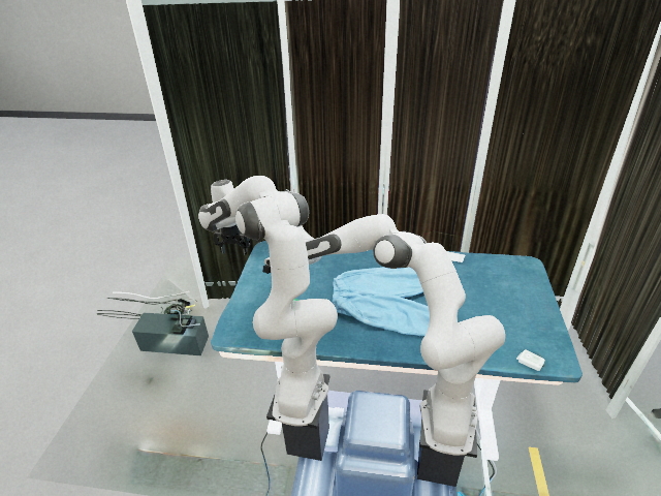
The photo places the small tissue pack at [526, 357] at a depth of 1.64 meters.
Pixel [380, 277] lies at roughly 2.03 meters from the camera.
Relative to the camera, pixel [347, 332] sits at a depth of 1.80 meters.
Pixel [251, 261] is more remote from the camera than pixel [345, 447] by 0.75 meters.
